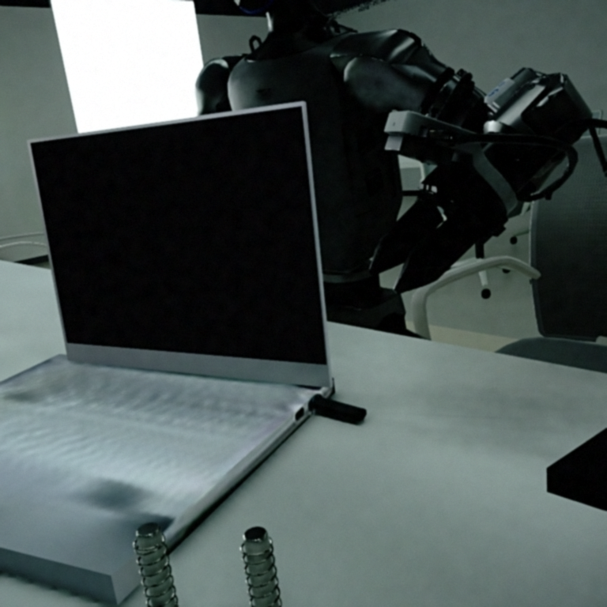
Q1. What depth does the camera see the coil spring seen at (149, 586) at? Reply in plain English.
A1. That's 30.7 cm.

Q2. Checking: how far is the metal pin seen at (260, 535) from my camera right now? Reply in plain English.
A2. 29.1 cm or so.

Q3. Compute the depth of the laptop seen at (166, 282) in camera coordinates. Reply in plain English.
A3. It's 61.8 cm away.

